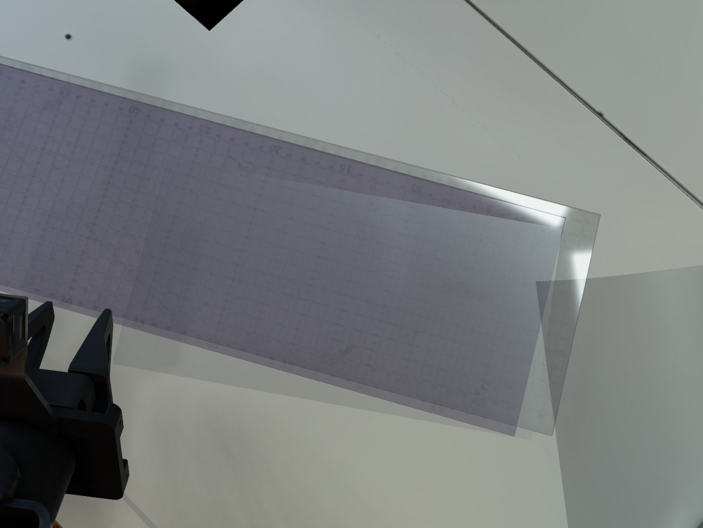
Question: Distance from point (615, 187) to point (329, 81), in m? A rough figure will do. Number only.
Answer: 0.21

Question: In this picture, how far from the camera is point (8, 56), in m? A rough figure will do. Number only.
Answer: 0.67

Question: Which one is closer to the lens, point (497, 89) or point (29, 337), in this image?
Answer: point (29, 337)

